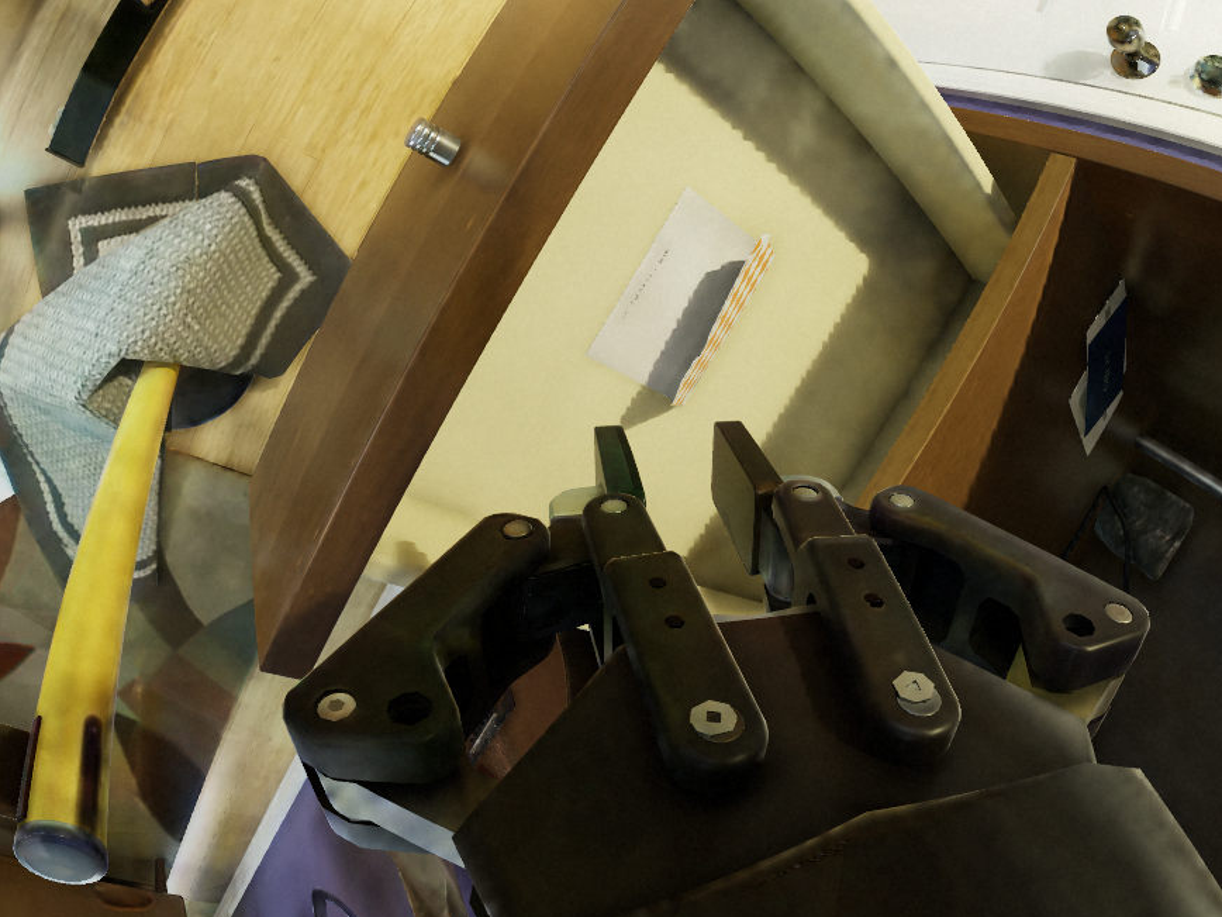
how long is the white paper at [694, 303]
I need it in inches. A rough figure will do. That's around 4 inches.
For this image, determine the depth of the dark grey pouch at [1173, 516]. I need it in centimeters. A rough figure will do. 38 centimeters or so.
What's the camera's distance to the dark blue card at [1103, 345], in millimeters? I'd say 317 millimeters.
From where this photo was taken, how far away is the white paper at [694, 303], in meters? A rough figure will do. Around 0.33 meters.
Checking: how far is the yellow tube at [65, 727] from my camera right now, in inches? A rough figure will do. It's roughly 14 inches from the lens.
